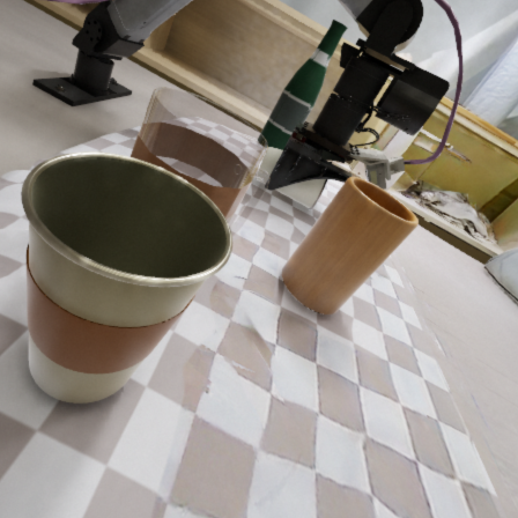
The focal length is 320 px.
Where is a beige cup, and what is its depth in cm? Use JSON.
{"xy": [150, 263], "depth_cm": 18.8}
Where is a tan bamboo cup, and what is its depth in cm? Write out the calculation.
Position in the image: (320, 259)
Endpoints: (304, 306), (389, 193)
Span in pixels = √((389 - 304)² + (306 - 193)²) = 141 px
True span ≈ 13.7 cm
Distance from the camera = focal length · true span / span in pixels = 320 · 13.7 / 141 = 31.1 cm
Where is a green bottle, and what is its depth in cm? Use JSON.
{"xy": [287, 113], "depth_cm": 66.0}
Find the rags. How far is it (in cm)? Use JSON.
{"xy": [441, 201], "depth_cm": 104.7}
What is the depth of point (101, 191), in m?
0.162
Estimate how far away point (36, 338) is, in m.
0.137
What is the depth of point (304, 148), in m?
0.434
